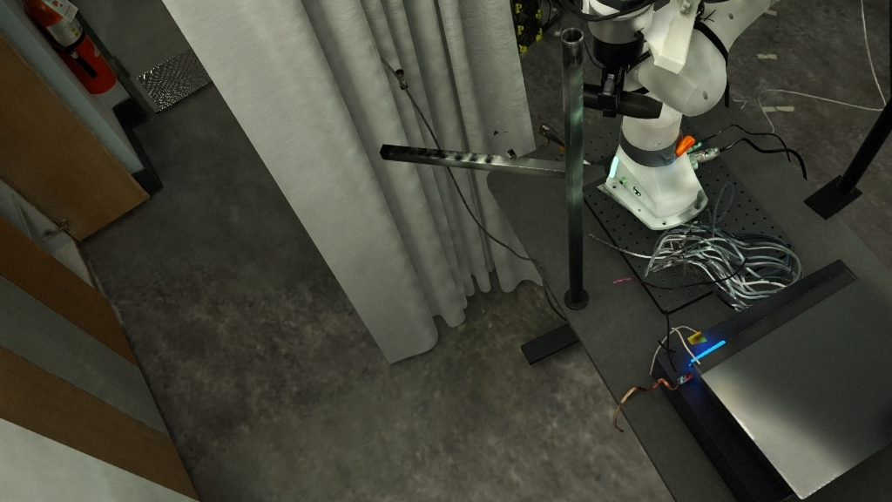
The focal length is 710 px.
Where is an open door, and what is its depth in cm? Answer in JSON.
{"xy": [24, 90], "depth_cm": 225.9}
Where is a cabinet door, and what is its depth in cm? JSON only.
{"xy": [100, 318], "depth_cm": 242.8}
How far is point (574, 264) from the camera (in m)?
1.323
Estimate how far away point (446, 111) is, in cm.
176.0
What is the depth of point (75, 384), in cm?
189.1
